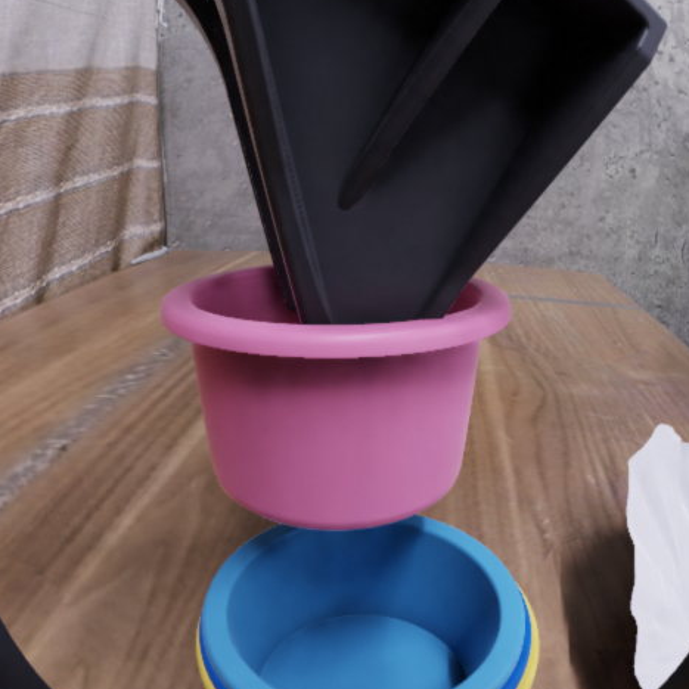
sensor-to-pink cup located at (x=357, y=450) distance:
9.3 cm
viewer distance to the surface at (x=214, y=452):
10.8 cm
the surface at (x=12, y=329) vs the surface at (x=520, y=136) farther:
the surface at (x=12, y=329)
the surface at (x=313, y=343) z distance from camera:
8.0 cm
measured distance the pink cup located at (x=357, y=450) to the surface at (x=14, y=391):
36.4 cm
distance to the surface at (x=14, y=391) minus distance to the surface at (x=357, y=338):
27.5 cm
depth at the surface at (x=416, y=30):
7.1 cm
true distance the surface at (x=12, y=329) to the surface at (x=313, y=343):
54.0 cm
